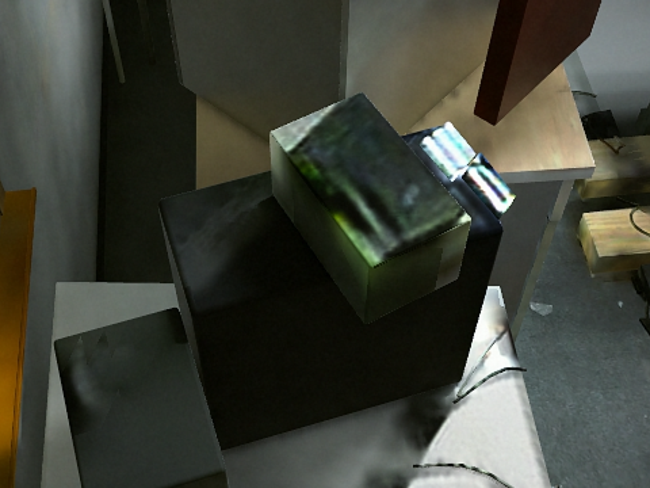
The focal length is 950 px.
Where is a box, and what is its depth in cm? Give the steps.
Location: (320, 179)
Endpoints: (307, 115), (431, 291)
Apparent span = √((431 - 307)² + (291 - 115)²) = 215 px
Actual span ≈ 25.2 cm
Distance from the camera = focal length × actual span / apparent span = 950 × 25.2 / 215 = 111.3 cm
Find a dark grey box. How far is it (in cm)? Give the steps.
Location: (159, 401)
Endpoints: (70, 433), (204, 396)
Apparent span = √((204 - 70)² + (433 - 396)²) = 139 px
Actual span ≈ 15.9 cm
Distance from the camera = focal length × actual span / apparent span = 950 × 15.9 / 139 = 108.7 cm
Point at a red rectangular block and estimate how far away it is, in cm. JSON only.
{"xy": [547, 41], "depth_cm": 139.7}
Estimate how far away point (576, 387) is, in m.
2.252
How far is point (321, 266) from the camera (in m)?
1.149
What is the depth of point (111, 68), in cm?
300.4
